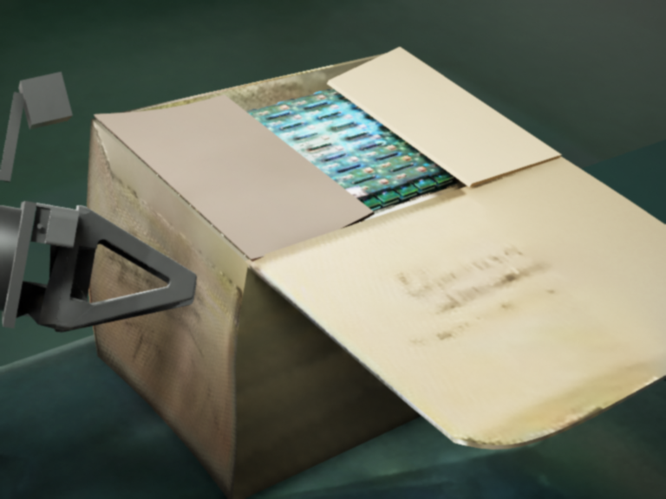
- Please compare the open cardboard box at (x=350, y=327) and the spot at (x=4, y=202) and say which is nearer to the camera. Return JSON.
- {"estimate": "open cardboard box at (x=350, y=327)"}
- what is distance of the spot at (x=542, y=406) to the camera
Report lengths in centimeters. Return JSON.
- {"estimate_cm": 68.7}
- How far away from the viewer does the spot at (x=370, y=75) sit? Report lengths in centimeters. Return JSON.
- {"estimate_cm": 98.0}
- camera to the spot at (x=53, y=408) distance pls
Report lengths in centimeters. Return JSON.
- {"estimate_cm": 94.3}
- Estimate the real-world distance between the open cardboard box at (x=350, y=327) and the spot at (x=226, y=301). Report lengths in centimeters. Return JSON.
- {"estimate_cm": 10.8}
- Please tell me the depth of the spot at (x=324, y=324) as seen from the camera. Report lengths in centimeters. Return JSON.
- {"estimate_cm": 73.5}
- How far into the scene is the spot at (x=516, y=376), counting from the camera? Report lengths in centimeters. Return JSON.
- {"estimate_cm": 71.1}
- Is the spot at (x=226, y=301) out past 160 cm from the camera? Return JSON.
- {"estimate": false}
